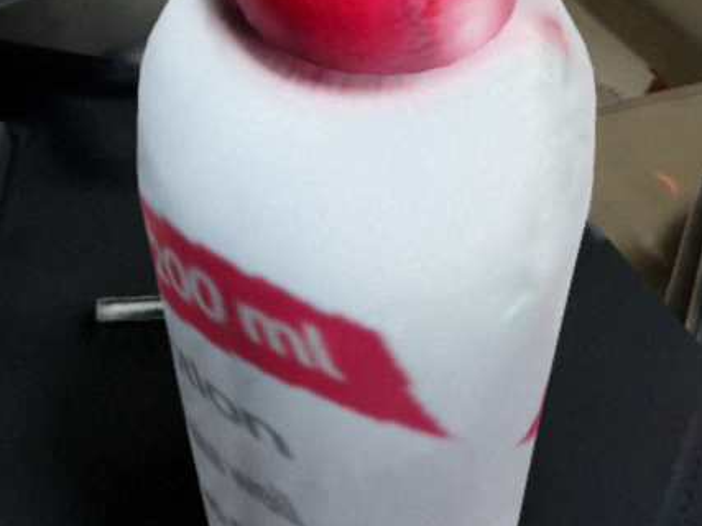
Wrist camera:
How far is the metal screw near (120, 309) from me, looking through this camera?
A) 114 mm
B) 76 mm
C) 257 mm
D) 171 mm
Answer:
C
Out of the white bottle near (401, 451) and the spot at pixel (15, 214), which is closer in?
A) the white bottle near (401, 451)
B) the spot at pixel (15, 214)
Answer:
A
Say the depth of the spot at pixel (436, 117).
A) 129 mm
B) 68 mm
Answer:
A
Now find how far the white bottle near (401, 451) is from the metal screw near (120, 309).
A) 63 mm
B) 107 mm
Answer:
B
